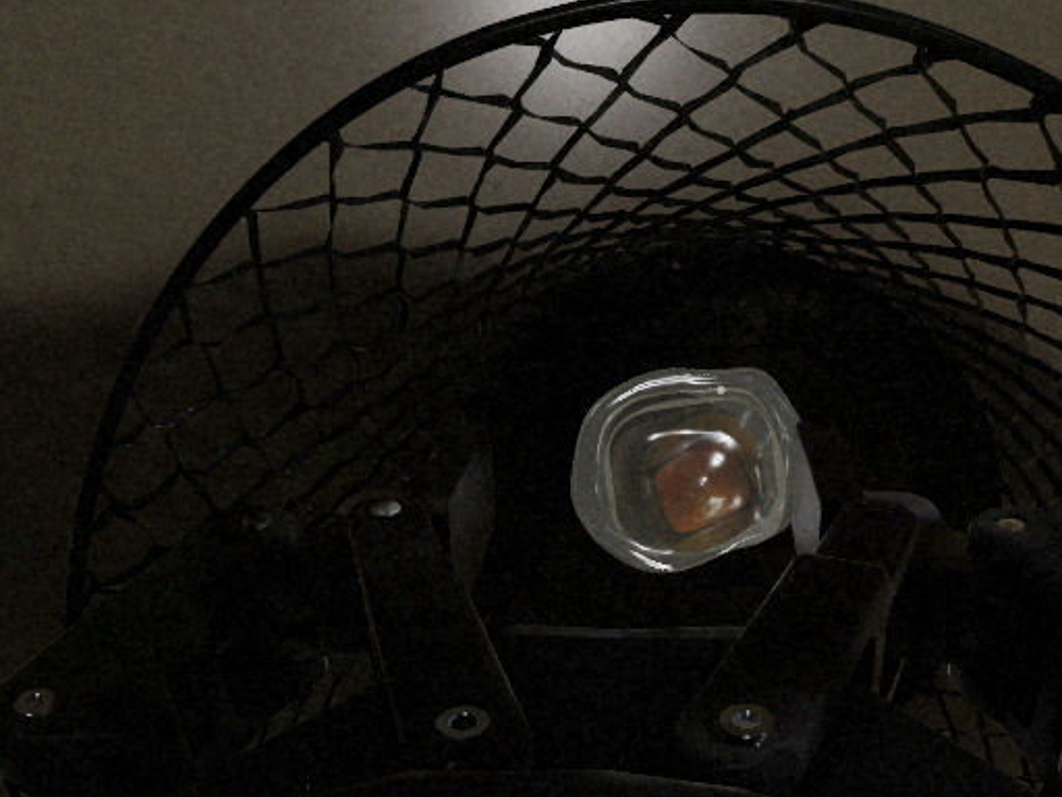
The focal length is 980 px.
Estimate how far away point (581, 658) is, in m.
0.104
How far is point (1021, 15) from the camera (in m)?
0.197
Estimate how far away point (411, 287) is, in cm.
20.7
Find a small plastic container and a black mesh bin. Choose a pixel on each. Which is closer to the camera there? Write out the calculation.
Small plastic container: pixel (662, 459), depth ≈ 17.7 cm
Black mesh bin: pixel (604, 326), depth ≈ 20.3 cm
Depths: 17.7 < 20.3
Closer: small plastic container
